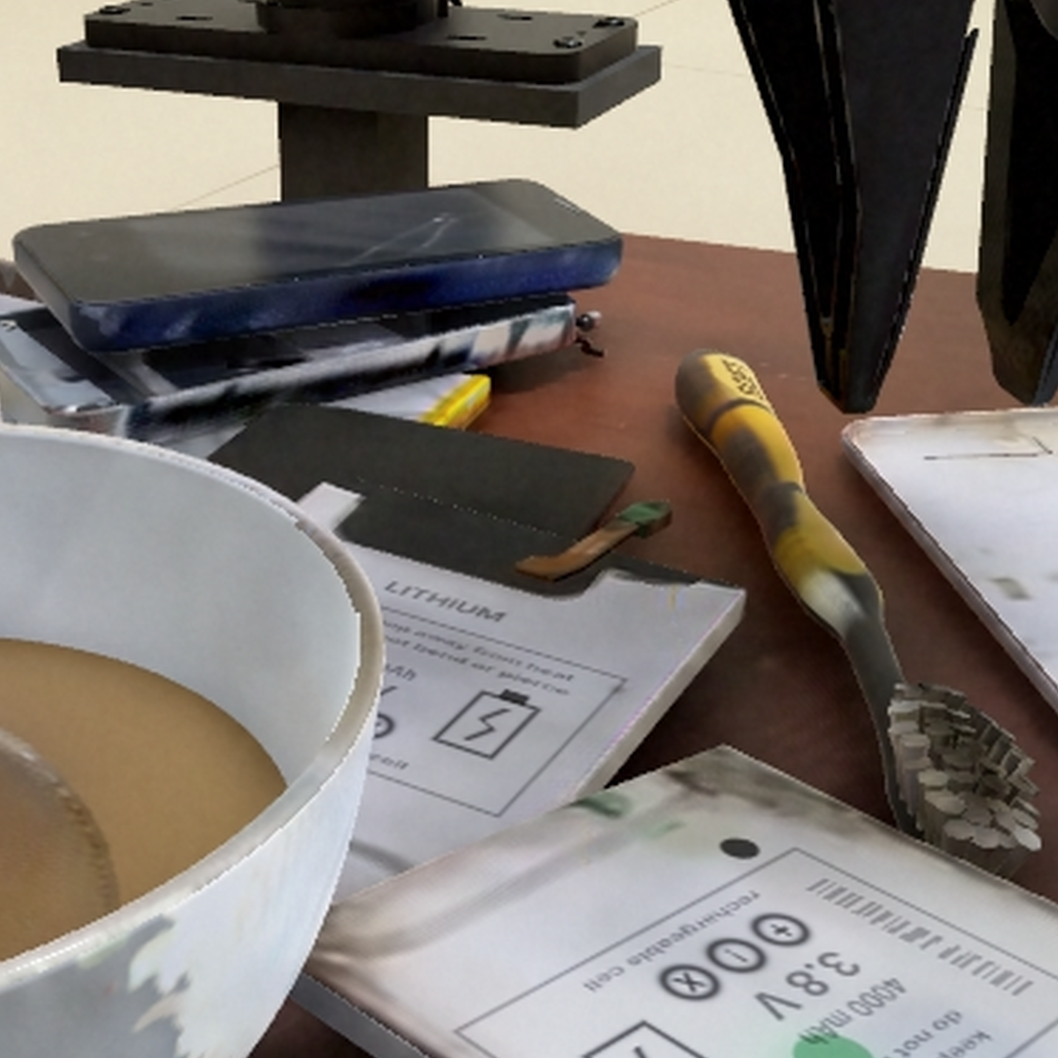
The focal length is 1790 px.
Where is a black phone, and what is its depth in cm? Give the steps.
Location: (154, 270)
Endpoints: (37, 293), (620, 234)
Apparent span = √((620 - 37)² + (293 - 234)²) = 586 px
Real span ≈ 11.8 cm
Depth = focal length · real span / apparent span = 1790 · 11.8 / 586 = 36.0 cm
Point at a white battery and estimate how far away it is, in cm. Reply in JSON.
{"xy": [753, 943], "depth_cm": 18.5}
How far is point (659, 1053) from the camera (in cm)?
16.8
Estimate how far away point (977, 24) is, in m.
1.389
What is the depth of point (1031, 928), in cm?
18.9
